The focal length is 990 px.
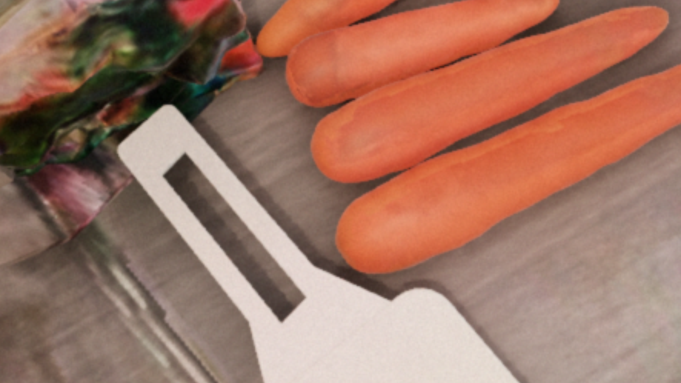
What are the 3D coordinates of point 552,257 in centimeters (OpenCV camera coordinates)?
(10.4, 3.2, 48.2)

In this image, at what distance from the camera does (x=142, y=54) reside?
445 millimetres

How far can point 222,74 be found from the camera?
51.2cm

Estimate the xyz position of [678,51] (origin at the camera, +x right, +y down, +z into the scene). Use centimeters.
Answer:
(17.4, -7.2, 50.4)

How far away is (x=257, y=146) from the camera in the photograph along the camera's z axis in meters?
0.52

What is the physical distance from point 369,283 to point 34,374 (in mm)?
173

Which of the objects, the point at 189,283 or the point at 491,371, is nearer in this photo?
the point at 491,371

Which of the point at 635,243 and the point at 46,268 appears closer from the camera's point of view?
the point at 635,243

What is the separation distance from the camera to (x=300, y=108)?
520mm

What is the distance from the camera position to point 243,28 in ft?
1.55

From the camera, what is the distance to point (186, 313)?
1.627ft

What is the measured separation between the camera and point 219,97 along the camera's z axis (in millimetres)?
527

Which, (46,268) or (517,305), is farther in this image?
(46,268)

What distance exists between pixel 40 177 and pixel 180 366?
12.6 cm

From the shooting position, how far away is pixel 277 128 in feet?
1.70

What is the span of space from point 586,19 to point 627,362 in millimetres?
178

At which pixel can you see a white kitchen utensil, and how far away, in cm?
(408, 369), 41.9 cm

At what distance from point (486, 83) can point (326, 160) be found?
0.281ft
